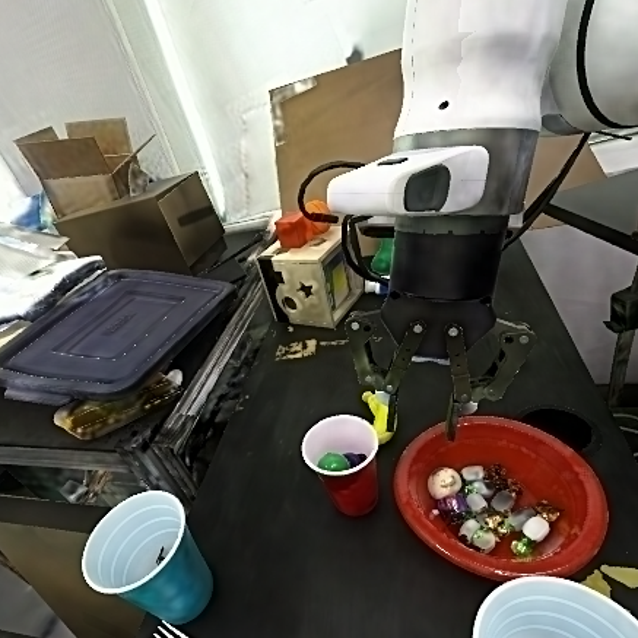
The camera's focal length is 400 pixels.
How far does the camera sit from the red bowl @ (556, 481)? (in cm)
39.2 centimeters
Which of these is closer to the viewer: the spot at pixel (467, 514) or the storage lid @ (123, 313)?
the spot at pixel (467, 514)
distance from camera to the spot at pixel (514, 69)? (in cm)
24.6 centimeters
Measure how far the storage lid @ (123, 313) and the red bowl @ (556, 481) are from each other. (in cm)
66.8 centimeters
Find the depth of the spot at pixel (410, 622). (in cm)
32.7 centimeters
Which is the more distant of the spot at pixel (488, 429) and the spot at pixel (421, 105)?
the spot at pixel (488, 429)
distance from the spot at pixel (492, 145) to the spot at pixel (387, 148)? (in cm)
69.6 centimeters
